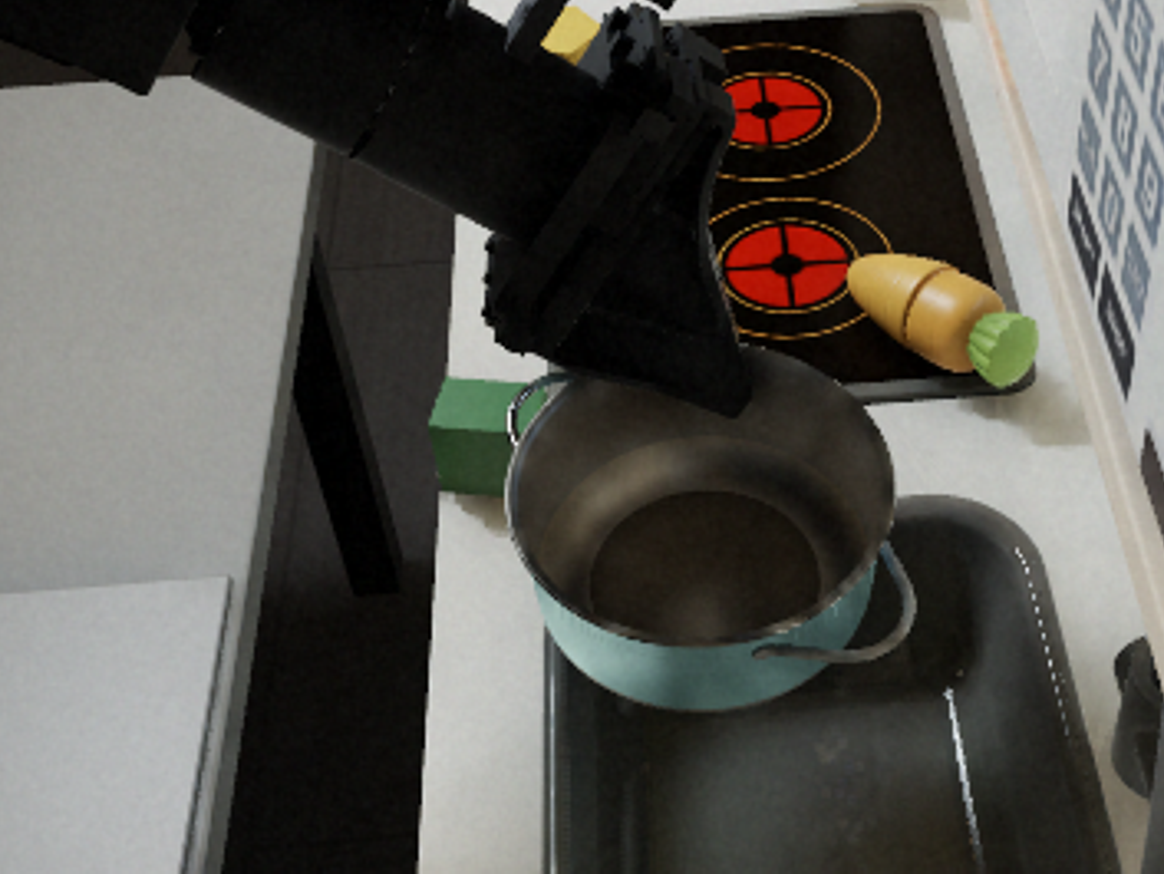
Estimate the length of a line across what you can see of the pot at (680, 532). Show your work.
Real size ≈ 11.6 cm
Opposite edges: (521, 560), (896, 500)
Size in the image = √((896 − 521)² + (560 − 500)²) = 380 px
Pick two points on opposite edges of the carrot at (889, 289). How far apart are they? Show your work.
Real size ≈ 3.0 cm
Opposite edges: (871, 319), (911, 257)
Size in the image = √((911 − 871)² + (319 − 257)²) = 74 px
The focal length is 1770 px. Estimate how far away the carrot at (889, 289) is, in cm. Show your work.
Depth = focal length × real size / size in the image = 1770 × 3.0 / 74 = 71.8 cm
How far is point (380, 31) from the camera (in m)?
0.492
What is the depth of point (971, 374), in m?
0.704
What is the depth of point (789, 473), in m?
0.615
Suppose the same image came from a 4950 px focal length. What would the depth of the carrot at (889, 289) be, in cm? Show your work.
Depth = focal length × real size / size in the image = 4950 × 3.0 / 74 = 200.7 cm
